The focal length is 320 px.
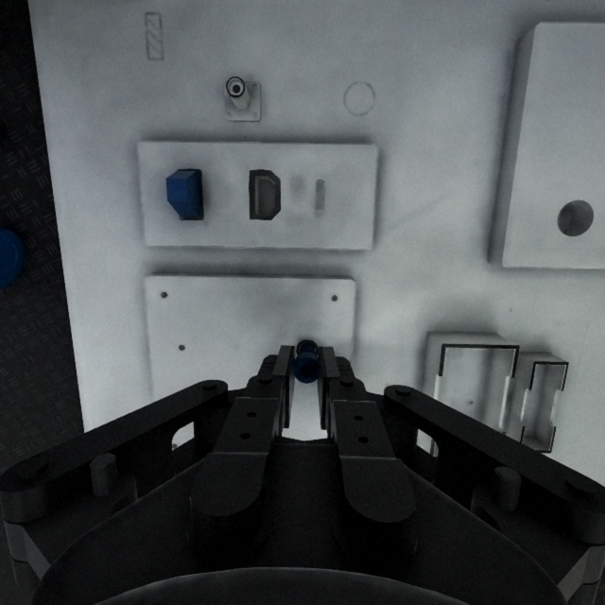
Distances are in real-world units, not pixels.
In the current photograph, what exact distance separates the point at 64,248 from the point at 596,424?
321 millimetres

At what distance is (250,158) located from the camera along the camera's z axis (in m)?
0.16

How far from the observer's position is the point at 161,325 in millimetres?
175

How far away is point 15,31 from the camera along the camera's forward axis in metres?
0.16

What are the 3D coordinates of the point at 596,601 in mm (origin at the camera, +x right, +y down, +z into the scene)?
(206, 209, 226)

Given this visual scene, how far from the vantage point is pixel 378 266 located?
0.17 meters

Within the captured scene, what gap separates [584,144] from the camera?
5.85 inches

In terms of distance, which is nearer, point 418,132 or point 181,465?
point 181,465

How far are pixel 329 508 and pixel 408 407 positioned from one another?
0.148 feet

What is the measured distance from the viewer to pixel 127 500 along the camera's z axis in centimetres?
7.3

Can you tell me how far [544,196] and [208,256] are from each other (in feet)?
0.56

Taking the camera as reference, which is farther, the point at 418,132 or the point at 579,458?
the point at 579,458

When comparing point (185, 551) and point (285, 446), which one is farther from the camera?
point (285, 446)

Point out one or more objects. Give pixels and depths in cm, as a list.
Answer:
- small blue fastener [307, 354]: 15.3 cm
- small blue block [181, 181]: 14.4 cm

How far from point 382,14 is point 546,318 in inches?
6.93

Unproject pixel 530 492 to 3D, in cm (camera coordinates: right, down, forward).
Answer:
(4.9, 4.1, 7.0)

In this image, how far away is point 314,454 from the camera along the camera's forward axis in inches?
3.06

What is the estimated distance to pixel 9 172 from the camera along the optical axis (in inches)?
6.87
